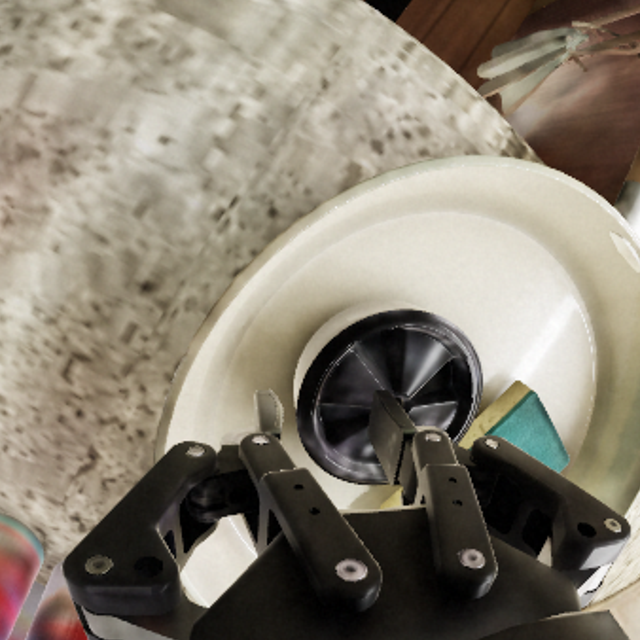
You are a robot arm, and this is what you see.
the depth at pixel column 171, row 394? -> 14.1 centimeters
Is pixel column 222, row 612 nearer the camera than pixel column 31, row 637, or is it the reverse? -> Pixel column 222, row 612
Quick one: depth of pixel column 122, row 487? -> 20.7 centimeters
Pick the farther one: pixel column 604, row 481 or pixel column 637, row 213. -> Pixel column 604, row 481
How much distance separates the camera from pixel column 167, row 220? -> 18.0 centimeters
